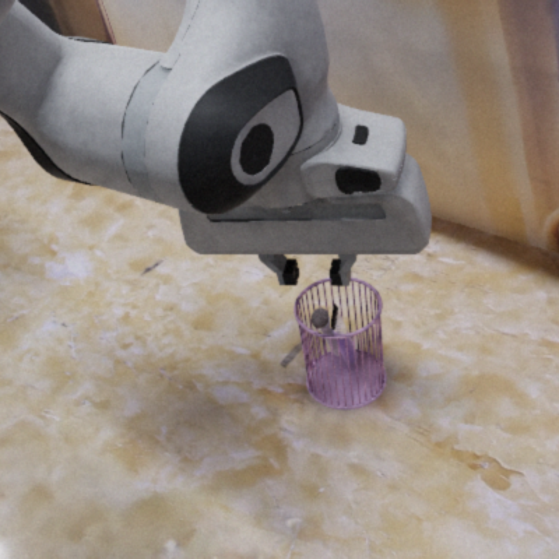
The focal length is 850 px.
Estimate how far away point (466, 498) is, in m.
0.71
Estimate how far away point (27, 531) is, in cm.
76.2
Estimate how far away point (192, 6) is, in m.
0.52
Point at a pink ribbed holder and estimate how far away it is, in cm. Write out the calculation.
Position in the image: (371, 379)
Opposite edges: (302, 346), (382, 341)
Apparent span = √((382 − 302)² + (346 − 341)²) = 80 px
Actual span ≈ 7.3 cm
Distance = focal length × actual span ÷ apparent span = 850 × 7.3 ÷ 80 = 77.6 cm
